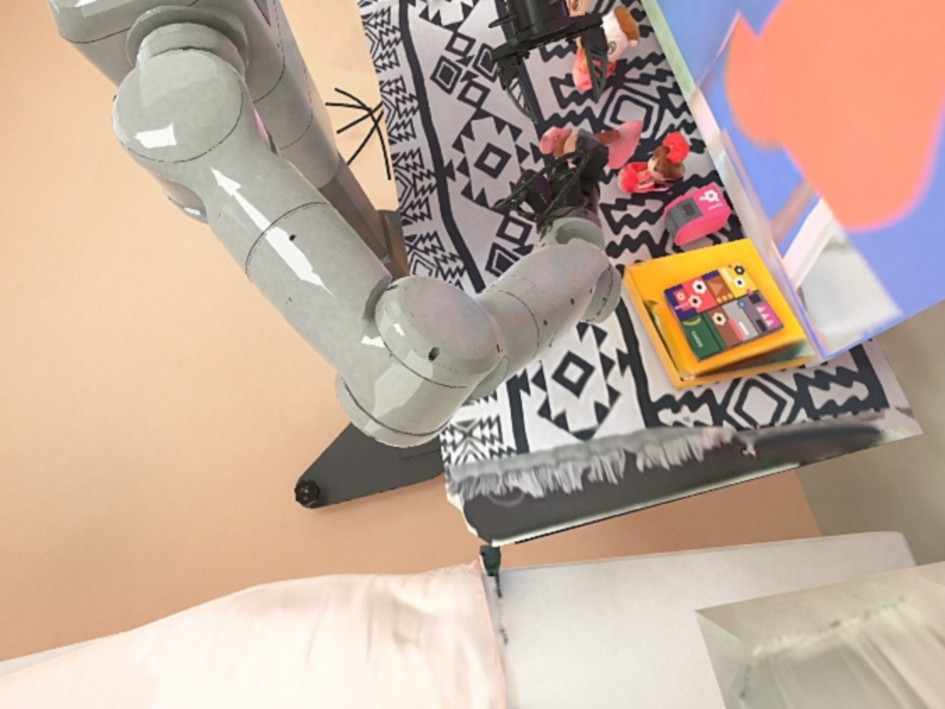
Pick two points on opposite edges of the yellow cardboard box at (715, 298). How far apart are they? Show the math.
Physical size ~ 18.7 cm
Edges: (704, 248), (733, 378)
Size in pixels = sqrt((733 - 704)**2 + (378 - 248)**2) = 133 px
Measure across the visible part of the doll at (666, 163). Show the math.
Physical size ~ 11.6 cm
Edges: (625, 192), (689, 147)
Size in pixels = sqrt((689 - 625)**2 + (192 - 147)**2) = 78 px
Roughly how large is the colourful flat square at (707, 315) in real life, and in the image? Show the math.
Physical size ~ 11.6 cm
Edges: (678, 327), (761, 294)
Size in pixels = sqrt((761 - 678)**2 + (327 - 294)**2) = 89 px
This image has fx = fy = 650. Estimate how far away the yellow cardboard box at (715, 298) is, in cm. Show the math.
Depth = focal length * physical size / size in pixels = 650 * 18.7 / 133 = 91.4 cm
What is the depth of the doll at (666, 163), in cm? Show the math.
Depth = focal length * physical size / size in pixels = 650 * 11.6 / 78 = 96.7 cm
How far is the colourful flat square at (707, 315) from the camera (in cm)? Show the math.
Depth = focal length * physical size / size in pixels = 650 * 11.6 / 89 = 84.7 cm
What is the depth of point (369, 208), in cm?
117.2
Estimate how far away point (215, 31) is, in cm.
59.7
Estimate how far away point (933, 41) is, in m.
0.631
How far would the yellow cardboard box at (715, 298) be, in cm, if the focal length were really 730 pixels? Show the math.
Depth = focal length * physical size / size in pixels = 730 * 18.7 / 133 = 102.6 cm
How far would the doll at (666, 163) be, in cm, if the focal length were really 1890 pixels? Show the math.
Depth = focal length * physical size / size in pixels = 1890 * 11.6 / 78 = 281.1 cm
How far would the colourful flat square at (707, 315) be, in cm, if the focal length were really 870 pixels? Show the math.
Depth = focal length * physical size / size in pixels = 870 * 11.6 / 89 = 113.4 cm
